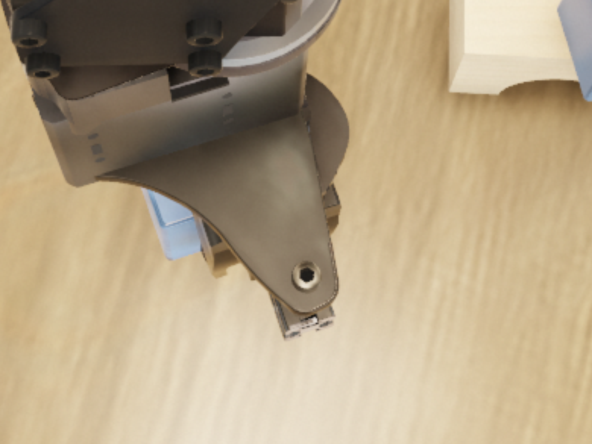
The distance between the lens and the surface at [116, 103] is 23.7 cm.
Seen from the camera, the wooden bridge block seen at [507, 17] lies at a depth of 40.2 cm.
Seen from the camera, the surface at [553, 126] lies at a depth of 42.6 cm.
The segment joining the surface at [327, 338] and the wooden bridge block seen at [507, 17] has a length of 10.1 cm.
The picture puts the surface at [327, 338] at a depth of 40.5 cm.
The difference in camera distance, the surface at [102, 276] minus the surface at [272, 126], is 13.0 cm.
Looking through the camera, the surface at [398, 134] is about 42.3 cm away.
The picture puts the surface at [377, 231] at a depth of 41.4 cm.
